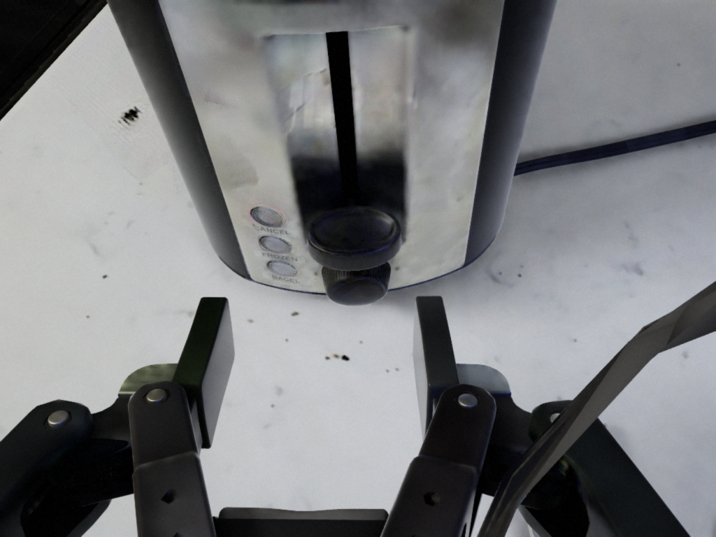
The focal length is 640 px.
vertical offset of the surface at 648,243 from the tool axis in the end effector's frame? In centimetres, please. You'd move 5.1 cm down.
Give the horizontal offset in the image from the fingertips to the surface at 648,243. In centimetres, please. About 15.7 cm right.
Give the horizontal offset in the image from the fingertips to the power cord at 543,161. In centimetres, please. About 10.8 cm right.
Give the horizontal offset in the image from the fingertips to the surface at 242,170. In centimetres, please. About 3.1 cm left.
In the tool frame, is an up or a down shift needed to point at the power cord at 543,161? The gripper should go down.
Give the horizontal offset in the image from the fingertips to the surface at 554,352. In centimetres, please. About 10.1 cm right.
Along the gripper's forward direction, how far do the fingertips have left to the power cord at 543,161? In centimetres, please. Still 17.0 cm.
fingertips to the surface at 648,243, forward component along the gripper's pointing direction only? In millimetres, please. I'd say 135 mm.
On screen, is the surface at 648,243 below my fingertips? No.
